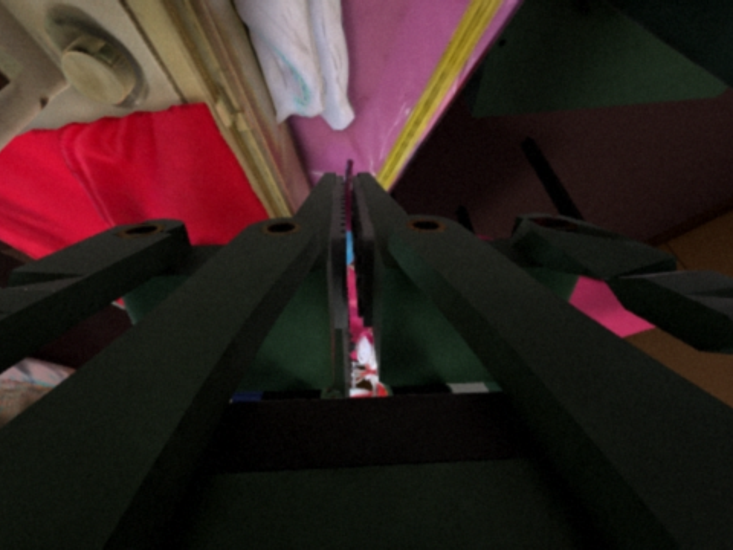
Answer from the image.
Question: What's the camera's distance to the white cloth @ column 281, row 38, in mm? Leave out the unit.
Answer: 167

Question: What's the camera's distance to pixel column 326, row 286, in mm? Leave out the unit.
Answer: 42

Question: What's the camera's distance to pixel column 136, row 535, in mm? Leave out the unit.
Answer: 12

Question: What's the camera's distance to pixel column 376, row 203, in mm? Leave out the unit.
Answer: 72

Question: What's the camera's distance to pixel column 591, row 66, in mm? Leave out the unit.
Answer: 621

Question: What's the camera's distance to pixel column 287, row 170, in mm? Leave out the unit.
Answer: 233

